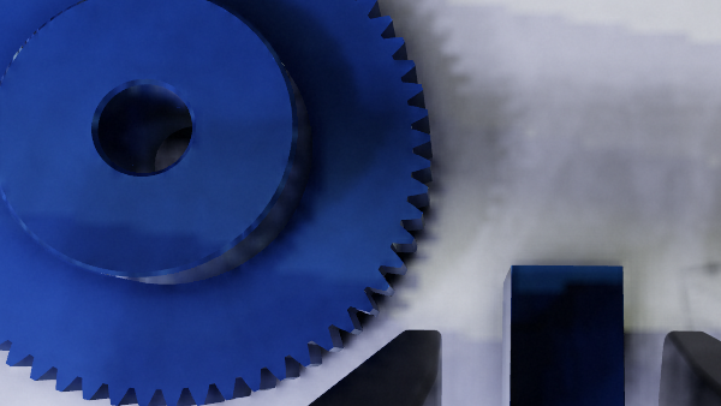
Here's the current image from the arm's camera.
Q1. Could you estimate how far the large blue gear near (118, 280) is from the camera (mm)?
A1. 121 mm

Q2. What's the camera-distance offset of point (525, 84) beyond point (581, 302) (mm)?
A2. 27 mm

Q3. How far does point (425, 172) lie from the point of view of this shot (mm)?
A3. 122 mm

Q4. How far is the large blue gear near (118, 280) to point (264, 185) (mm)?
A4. 23 mm

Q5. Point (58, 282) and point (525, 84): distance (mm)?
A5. 63 mm

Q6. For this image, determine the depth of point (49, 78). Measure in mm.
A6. 114 mm

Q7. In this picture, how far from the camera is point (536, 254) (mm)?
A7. 126 mm

